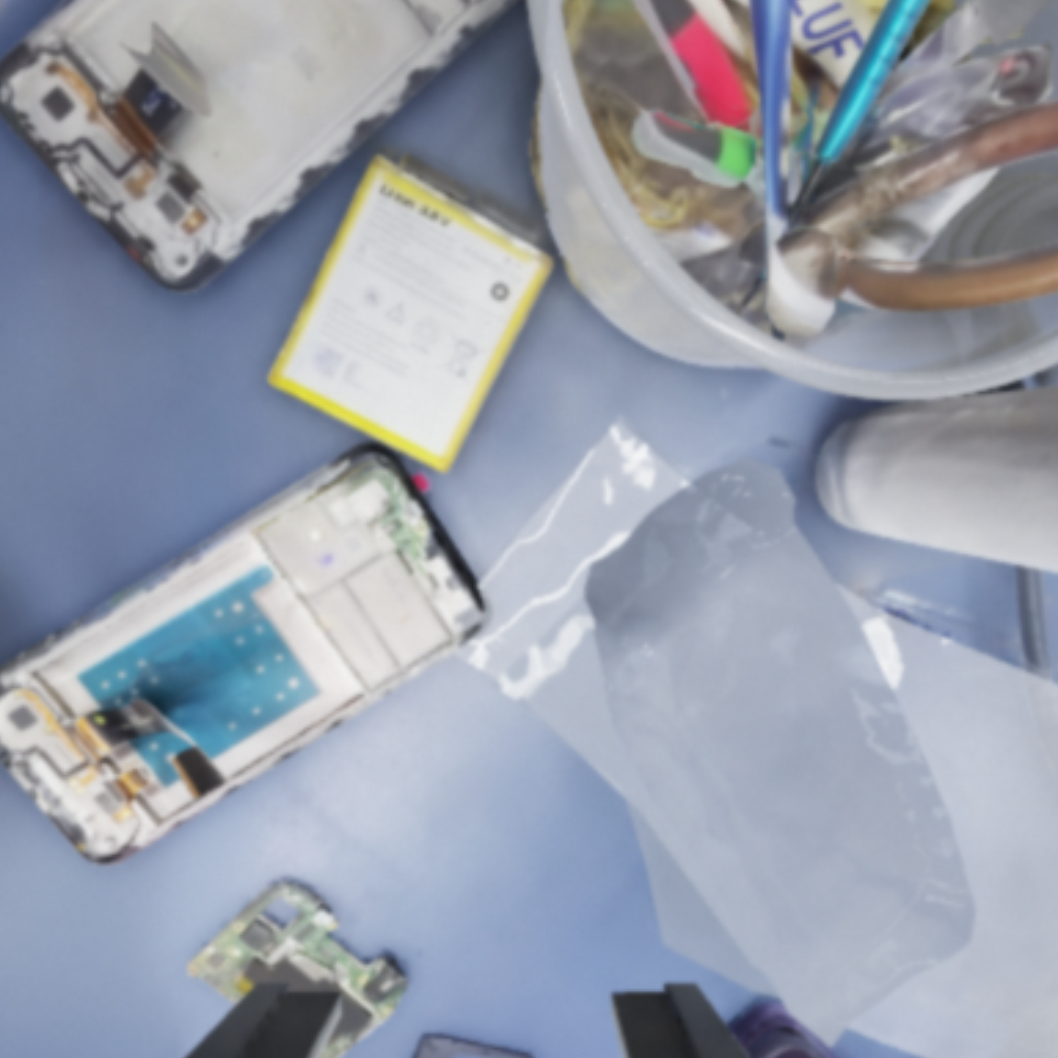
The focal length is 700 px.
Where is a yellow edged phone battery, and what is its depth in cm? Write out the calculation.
Location: (442, 282)
Edge pixels: (355, 426), (465, 206)
Size in the image = √((465 - 355)² + (426 - 206)²) = 246 px
Real size ≈ 7.2 cm
Distance from the camera = focal length · real size / size in the image = 700 · 7.2 / 246 = 20.5 cm
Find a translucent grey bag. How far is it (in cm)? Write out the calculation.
Location: (756, 670)
Edge pixels: (651, 509), (898, 986)
Size in the image = √((898 - 651)² + (986 - 509)²) = 537 px
Real size ≈ 17.9 cm
Distance from the camera = focal length · real size / size in the image = 700 · 17.9 / 537 = 23.3 cm
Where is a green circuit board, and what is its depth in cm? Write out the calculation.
Location: (276, 962)
Edge pixels: (232, 920), (380, 1023)
Size in the image = √((380 - 232)² + (1023 - 920)²) = 180 px
Real size ≈ 6.5 cm
Distance from the camera = focal length · real size / size in the image = 700 · 6.5 / 180 = 25.3 cm
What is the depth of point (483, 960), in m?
0.256
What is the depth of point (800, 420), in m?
0.238
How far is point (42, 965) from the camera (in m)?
0.235
